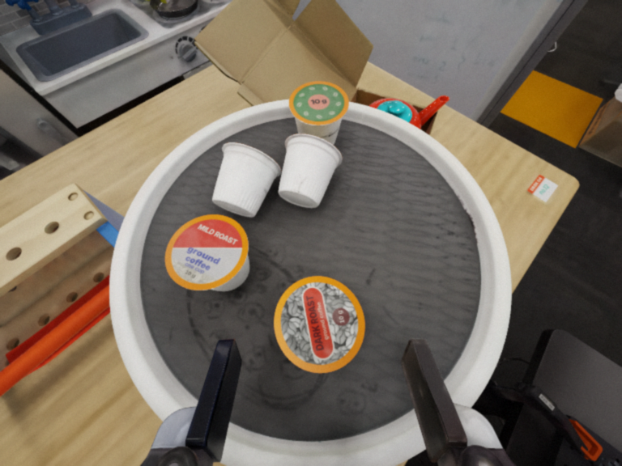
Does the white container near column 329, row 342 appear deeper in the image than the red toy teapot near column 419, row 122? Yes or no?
no
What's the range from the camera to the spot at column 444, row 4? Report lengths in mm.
784 mm
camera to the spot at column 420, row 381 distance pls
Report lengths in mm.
99 mm
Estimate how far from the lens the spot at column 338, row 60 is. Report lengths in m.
0.414 m
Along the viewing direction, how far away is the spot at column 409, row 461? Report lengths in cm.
90.6 cm
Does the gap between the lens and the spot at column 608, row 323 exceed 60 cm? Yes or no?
yes
